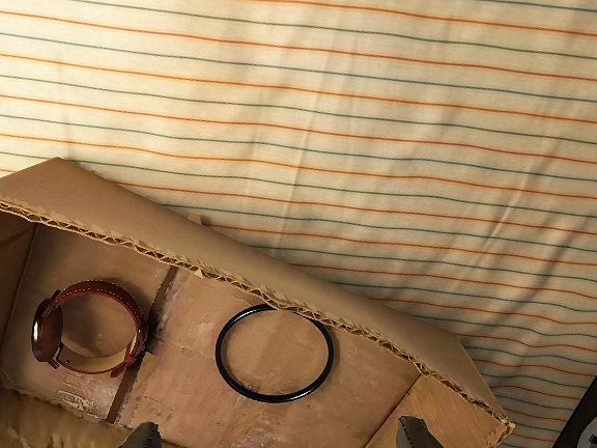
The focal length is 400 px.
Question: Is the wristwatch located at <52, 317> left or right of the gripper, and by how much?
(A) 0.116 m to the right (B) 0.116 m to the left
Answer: (B)

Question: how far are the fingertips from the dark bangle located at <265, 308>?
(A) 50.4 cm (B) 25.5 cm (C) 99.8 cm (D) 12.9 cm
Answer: (D)

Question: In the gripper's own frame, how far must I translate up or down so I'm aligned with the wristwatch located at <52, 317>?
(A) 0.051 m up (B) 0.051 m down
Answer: (B)

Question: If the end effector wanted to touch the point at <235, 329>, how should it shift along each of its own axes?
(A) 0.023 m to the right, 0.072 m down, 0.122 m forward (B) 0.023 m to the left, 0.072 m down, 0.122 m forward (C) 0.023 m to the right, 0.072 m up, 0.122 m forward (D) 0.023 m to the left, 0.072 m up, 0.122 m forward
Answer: (B)

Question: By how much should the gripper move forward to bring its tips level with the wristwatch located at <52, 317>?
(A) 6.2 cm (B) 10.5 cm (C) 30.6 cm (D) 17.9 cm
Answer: (B)

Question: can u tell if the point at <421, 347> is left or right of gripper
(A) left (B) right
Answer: (B)

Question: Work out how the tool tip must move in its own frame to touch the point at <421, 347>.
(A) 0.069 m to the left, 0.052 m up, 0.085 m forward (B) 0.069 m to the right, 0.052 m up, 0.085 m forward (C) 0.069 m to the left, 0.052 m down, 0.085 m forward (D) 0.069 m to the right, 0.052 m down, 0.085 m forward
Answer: (D)

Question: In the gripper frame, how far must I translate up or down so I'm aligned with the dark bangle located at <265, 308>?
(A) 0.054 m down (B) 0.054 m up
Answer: (A)

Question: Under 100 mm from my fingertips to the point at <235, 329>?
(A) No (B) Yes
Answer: (A)

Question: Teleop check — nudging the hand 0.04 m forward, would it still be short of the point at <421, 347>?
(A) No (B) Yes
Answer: (B)

